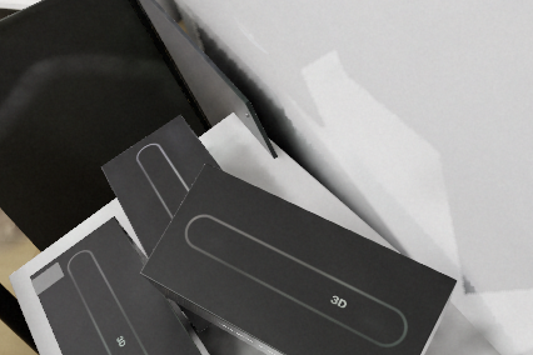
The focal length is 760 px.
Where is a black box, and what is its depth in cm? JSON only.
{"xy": [357, 334], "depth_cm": 51.1}
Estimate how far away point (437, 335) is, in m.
0.584
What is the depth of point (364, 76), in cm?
45.1
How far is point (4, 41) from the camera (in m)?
1.188
